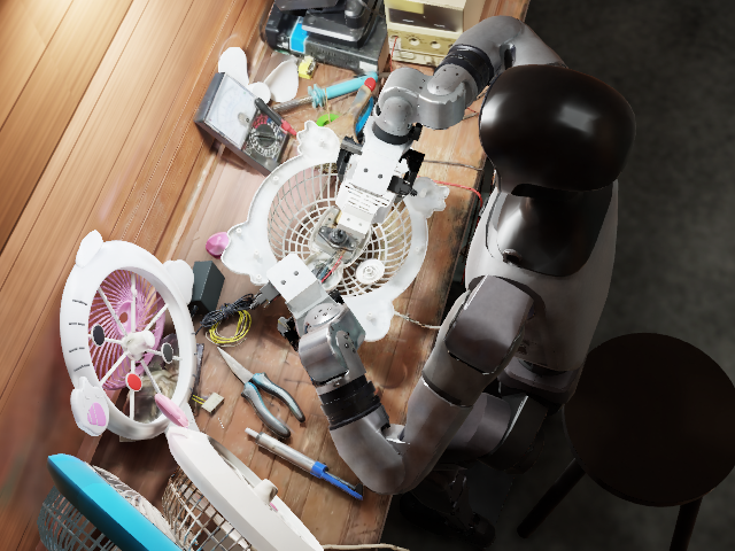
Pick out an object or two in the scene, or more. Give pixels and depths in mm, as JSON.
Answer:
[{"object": "blue fan", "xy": [76, 475], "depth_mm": 1037}, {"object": "white fan housing", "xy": [237, 256], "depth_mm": 1315}, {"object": "black analog multimeter", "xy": [221, 117], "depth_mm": 1430}, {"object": "stool", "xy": [624, 404], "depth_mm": 1586}, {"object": "long nose pliers", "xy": [249, 395], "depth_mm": 1333}]

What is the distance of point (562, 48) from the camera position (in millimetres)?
2485

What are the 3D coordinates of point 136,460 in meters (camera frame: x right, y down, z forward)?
(-0.322, 0.258, 1.313)

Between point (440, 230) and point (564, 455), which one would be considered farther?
point (564, 455)

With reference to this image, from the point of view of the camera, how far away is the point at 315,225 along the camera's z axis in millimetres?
1406

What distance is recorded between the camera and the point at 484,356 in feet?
3.156

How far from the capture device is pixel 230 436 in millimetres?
1321

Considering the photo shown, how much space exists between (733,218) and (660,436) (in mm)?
869

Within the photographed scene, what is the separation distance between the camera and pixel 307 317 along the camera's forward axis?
111.2cm

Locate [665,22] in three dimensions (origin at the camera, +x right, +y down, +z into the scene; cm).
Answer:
(80.0, -68.0, 250.7)

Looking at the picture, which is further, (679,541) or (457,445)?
(679,541)

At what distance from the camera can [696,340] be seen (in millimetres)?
2090

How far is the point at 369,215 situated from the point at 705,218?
1.258 meters

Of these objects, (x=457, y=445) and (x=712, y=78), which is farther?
(x=712, y=78)

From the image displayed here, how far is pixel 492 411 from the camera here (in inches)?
51.63

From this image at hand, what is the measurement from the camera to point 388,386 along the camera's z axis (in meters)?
1.341

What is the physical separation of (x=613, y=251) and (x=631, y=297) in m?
1.036

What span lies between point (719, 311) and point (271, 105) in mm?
1161
